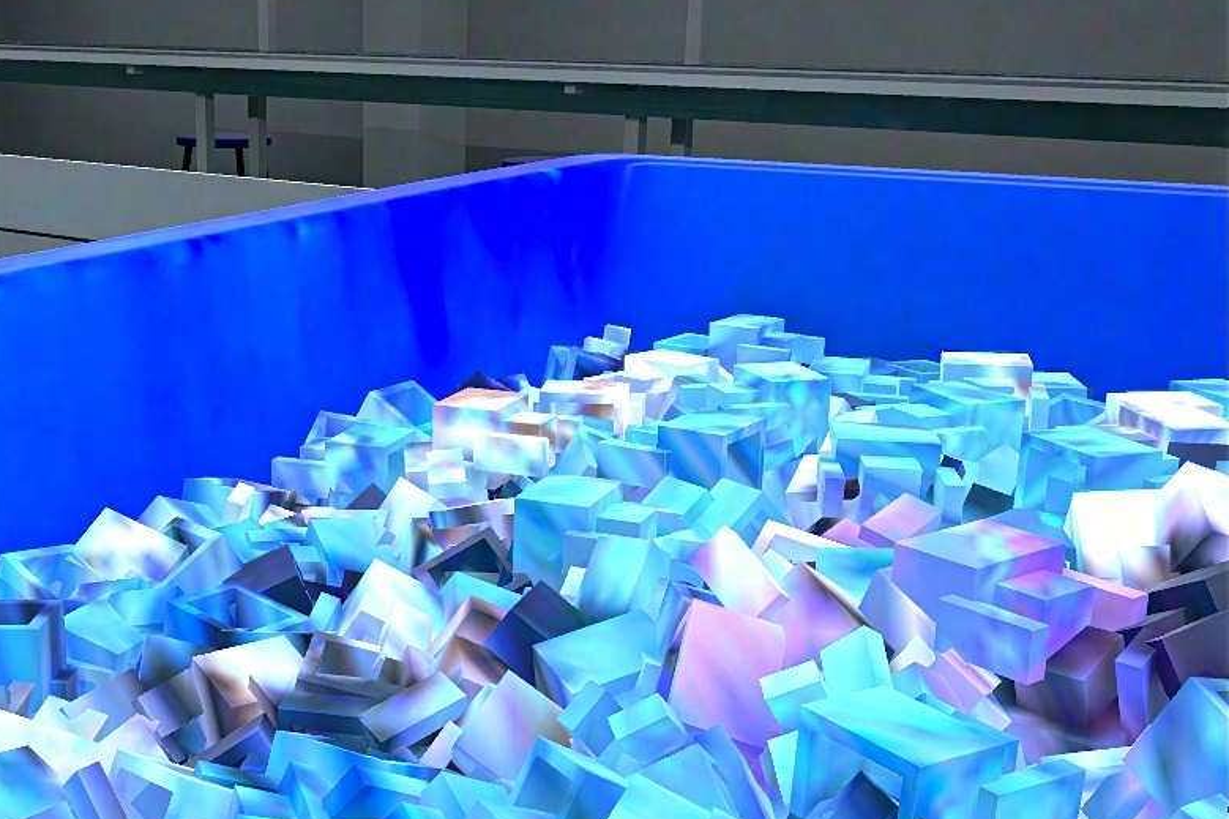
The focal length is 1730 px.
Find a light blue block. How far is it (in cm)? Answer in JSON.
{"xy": [1023, 805], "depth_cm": 17.2}
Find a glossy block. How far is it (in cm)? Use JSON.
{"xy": [584, 400], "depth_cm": 33.1}
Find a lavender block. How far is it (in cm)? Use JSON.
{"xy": [969, 575], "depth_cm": 19.9}
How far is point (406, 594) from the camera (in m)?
0.255
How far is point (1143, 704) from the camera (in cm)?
19.1
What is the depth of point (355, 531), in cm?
29.7
